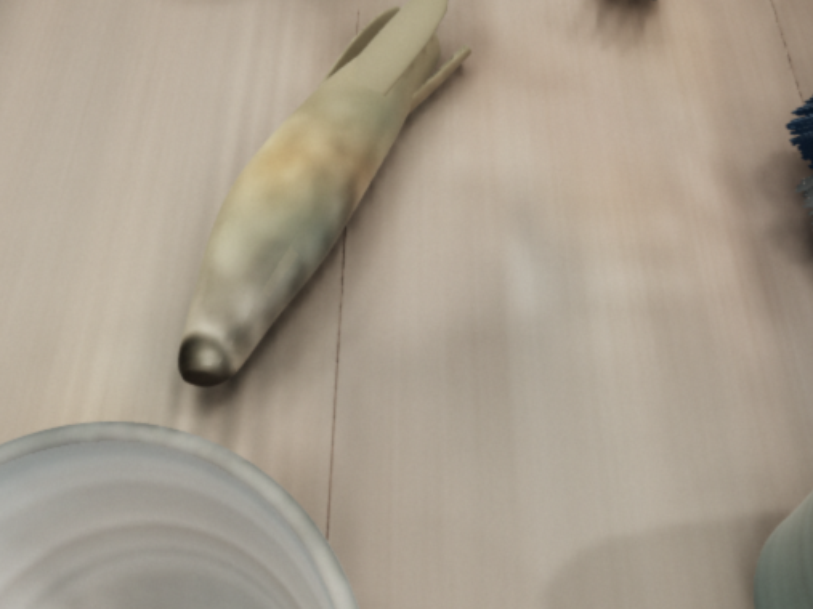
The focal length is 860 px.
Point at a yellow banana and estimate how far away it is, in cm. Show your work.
Pixel: (392, 76)
Endpoints: (263, 145), (354, 210)
Size in the image = sqrt((354 - 263)^2 + (210 - 145)^2) = 112 px
Real size ≈ 3.3 cm
Distance = focal length * real size / size in the image = 860 * 3.3 / 112 = 25.3 cm
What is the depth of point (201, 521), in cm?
18.4
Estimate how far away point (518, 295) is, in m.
0.254
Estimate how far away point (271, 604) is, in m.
0.196
